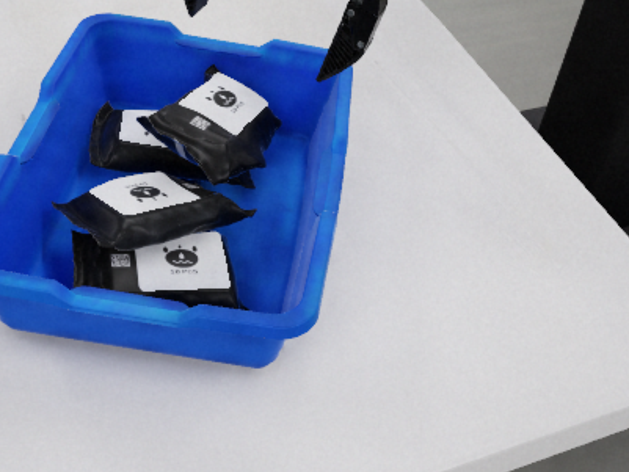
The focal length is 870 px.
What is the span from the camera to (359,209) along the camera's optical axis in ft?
2.423

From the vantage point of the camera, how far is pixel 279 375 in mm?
606

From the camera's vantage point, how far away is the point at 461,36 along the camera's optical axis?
2.436 meters

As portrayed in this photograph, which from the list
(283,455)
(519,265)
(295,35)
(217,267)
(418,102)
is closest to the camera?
(283,455)

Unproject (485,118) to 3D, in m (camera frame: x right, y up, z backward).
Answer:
(0.168, 0.115, -0.856)

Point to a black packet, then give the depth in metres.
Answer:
(209, 134), 0.676 metres

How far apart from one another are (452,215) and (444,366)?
0.164m

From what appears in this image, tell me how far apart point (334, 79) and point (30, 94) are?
0.910 ft

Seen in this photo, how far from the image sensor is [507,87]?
2.283 meters

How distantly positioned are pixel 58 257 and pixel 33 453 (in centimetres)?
16.4

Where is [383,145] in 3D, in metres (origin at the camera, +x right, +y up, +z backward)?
(0.064, 0.084, -0.805)

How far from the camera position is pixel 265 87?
0.772 meters

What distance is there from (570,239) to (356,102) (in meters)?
0.243

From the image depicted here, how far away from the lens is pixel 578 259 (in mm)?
728

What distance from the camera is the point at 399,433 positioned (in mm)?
585

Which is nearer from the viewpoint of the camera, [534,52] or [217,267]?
[217,267]

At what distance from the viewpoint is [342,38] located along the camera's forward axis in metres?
0.633

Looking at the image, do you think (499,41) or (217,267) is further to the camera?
(499,41)
